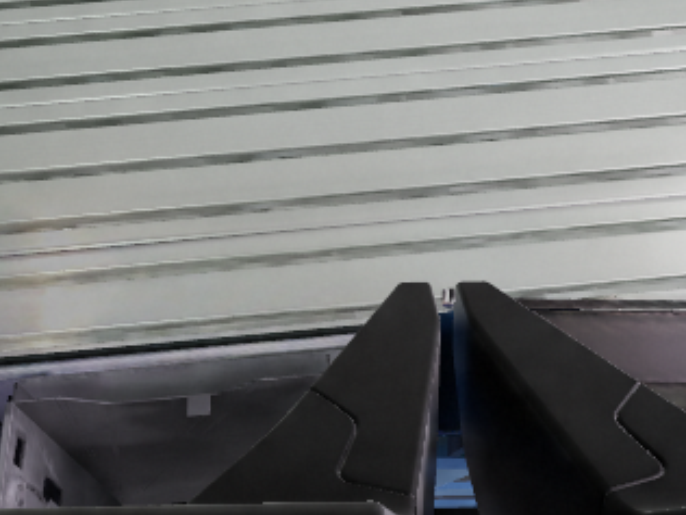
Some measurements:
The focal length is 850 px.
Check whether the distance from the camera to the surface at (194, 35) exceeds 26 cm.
Yes.
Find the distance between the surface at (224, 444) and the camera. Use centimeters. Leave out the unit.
35.9
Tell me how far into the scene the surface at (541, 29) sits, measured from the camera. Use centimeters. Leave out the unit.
60.1
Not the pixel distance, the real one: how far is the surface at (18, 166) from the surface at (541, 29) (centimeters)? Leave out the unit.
36.9
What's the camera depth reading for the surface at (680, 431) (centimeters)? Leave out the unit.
6.5
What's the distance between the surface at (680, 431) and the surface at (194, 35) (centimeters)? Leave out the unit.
59.2
